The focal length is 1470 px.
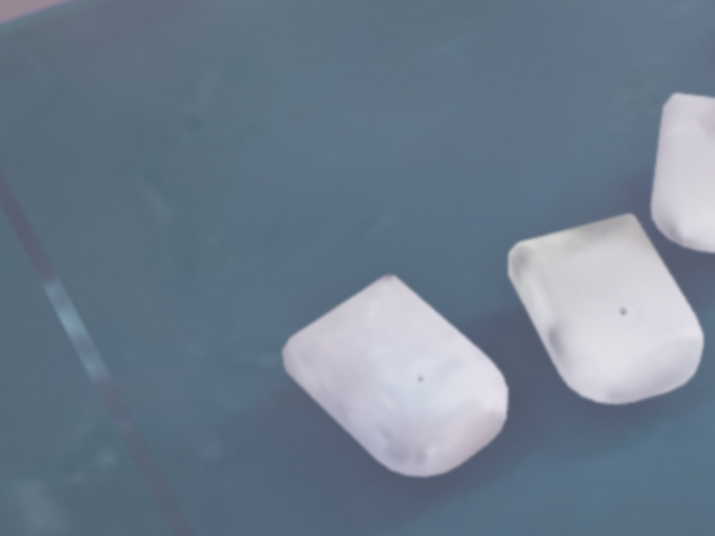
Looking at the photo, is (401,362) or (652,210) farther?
(652,210)

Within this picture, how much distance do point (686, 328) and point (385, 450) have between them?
0.049m

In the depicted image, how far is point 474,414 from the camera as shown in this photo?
207mm

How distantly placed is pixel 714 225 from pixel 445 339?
49mm

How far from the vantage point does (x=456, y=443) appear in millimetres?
206

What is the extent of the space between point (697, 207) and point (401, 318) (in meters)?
0.052

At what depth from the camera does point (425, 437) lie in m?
0.205

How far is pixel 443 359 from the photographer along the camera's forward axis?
21.3 centimetres

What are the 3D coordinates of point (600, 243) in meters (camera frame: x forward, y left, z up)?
(0.227, -0.038, 0.004)

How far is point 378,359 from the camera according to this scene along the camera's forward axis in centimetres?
21.4

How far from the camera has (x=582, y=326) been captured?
216mm

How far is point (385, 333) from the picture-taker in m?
0.217

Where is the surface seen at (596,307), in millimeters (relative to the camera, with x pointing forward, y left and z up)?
(219, -36, -6)

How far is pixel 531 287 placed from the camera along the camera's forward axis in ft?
0.735

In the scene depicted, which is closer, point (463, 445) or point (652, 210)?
point (463, 445)

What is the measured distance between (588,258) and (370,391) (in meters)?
0.042

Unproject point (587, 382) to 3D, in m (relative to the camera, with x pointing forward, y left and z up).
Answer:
(0.213, -0.034, -0.017)

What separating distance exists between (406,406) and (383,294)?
21 mm

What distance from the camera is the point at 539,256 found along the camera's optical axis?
0.226 m
